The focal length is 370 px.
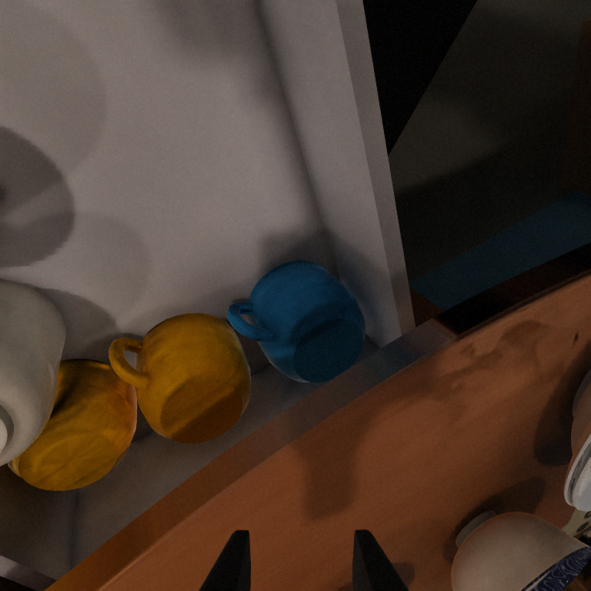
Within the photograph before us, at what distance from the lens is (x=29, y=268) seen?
0.24 meters

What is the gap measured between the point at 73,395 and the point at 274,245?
17.9 cm

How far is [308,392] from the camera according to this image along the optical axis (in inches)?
12.72

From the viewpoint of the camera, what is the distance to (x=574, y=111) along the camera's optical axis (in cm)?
119.6

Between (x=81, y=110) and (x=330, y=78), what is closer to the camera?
(x=330, y=78)

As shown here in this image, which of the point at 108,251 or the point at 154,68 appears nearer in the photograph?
the point at 154,68

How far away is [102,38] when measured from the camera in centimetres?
20.1

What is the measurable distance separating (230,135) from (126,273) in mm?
121

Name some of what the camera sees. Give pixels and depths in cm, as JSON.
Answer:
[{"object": "yellow cup", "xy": [213, 372], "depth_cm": 25.9}, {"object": "blue cup", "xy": [302, 346], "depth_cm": 26.5}]

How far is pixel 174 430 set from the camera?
0.863 ft

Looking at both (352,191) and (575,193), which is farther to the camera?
(575,193)

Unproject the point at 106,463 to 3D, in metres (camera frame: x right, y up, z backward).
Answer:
(-0.136, -0.121, -0.268)

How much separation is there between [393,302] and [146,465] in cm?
24.9

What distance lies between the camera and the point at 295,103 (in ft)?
0.79

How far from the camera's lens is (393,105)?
0.69 m

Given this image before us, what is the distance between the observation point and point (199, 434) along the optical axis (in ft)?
0.90

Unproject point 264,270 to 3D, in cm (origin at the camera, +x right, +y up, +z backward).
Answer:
(-2.6, 2.1, -30.8)

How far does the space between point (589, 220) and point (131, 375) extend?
59.77 inches
